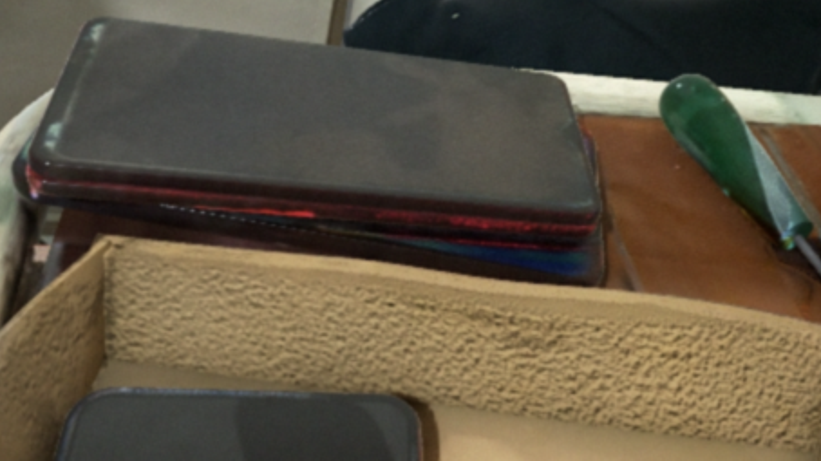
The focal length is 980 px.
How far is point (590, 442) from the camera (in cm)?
24.4
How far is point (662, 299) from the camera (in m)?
0.243
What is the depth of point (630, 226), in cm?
31.7
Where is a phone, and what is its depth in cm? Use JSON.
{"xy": [129, 118], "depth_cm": 26.6}
